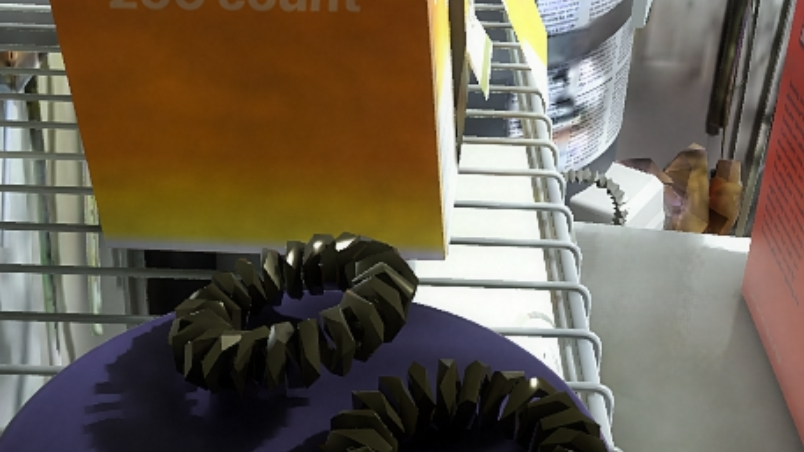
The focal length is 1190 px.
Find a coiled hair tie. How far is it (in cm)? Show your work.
Pixel: (217, 335)
Edge pixels: (174, 357), (414, 273)
Span in pixels = √((414 − 174)² + (357 − 273)²) = 254 px
Real span ≈ 3.7 cm
Distance from the camera = focal length × real span ÷ span in pixels = 1190 × 3.7 ÷ 254 = 17.3 cm
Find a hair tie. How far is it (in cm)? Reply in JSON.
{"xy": [382, 408], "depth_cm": 16.2}
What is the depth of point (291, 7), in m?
0.320
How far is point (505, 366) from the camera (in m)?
0.187
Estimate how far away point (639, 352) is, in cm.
86.6
